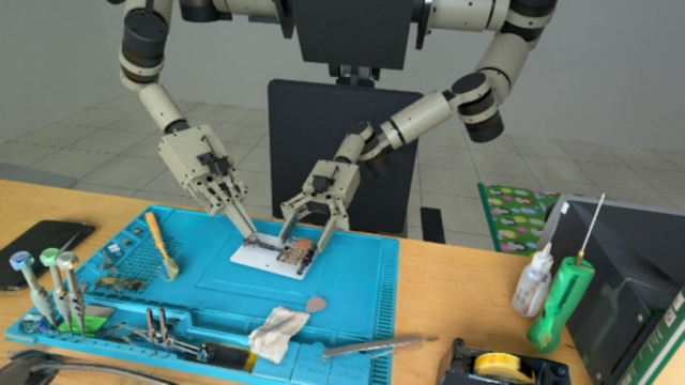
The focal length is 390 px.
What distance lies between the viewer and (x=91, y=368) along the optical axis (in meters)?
0.413

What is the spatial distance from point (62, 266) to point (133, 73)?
1.115 feet

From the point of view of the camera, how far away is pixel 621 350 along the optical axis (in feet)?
1.331

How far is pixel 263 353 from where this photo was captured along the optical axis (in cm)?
44.1

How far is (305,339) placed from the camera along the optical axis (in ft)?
1.580

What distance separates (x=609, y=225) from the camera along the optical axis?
50.4 cm

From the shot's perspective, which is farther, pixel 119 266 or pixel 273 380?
pixel 119 266

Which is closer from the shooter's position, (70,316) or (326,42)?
(70,316)

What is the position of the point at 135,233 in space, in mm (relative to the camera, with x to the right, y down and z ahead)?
(-342, 68, 640)

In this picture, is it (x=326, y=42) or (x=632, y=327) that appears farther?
(x=326, y=42)

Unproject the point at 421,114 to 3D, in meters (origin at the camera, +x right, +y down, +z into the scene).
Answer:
(0.163, -0.161, 0.803)

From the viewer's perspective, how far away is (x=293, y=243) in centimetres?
61.6

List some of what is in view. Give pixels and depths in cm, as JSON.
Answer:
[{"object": "white cloth", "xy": [270, 338], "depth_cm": 45.9}, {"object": "black cable", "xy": [66, 366], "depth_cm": 41.7}]

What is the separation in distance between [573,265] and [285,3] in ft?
2.787

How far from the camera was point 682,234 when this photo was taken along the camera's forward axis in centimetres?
49.9

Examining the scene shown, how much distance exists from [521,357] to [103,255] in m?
0.589

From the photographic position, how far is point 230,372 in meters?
0.425

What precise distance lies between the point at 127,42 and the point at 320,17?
50.5cm
